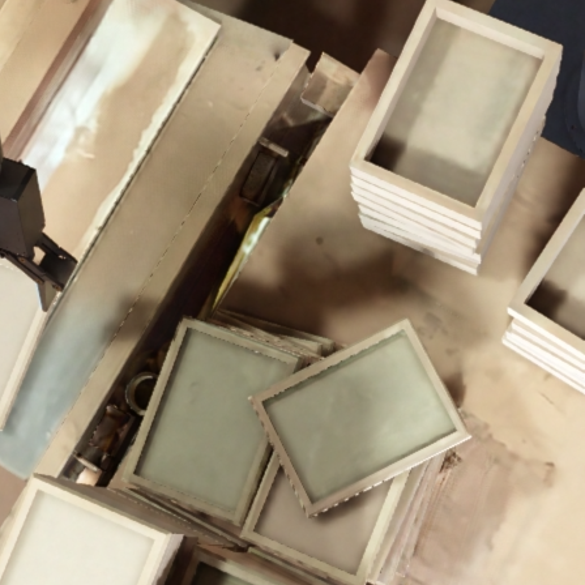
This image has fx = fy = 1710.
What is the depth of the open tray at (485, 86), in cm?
156.5
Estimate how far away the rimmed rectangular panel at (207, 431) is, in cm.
170.0
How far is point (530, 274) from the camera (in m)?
1.499
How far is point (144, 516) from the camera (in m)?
1.456
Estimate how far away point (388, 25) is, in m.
2.661
